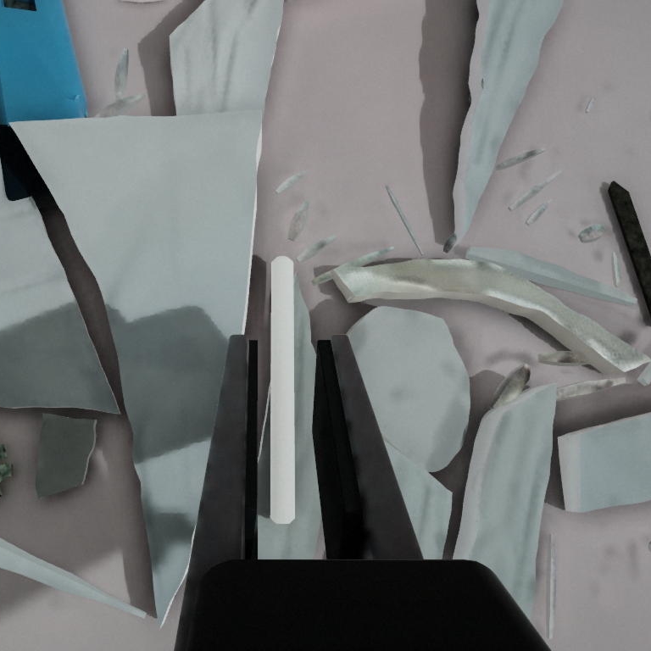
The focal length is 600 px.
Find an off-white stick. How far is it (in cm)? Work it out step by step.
Position in the image: (286, 347)
Opposite edges: (282, 255), (282, 523)
Apparent span = 523 - 255 = 268 px
Actual span: about 7.9 cm
Distance from the camera = focal length * actual span / apparent span = 600 * 7.9 / 268 = 17.7 cm
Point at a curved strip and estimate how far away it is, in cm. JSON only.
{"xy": [611, 353], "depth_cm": 18.3}
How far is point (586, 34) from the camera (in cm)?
22.0
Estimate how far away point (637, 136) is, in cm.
21.0
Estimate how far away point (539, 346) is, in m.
0.192
